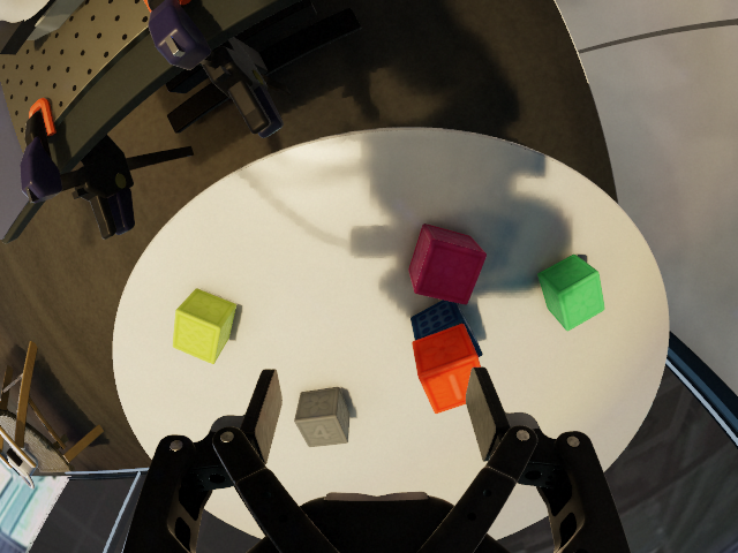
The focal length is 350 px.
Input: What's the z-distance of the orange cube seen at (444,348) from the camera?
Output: about 29.9cm
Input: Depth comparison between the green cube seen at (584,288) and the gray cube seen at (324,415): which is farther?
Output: the gray cube
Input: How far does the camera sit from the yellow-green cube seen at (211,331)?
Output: about 32.7cm
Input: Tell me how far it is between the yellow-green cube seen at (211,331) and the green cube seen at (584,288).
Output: about 38.7cm
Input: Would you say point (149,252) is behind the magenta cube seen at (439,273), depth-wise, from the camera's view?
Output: yes
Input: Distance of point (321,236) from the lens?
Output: about 34.4cm
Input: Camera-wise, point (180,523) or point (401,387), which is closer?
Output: point (180,523)
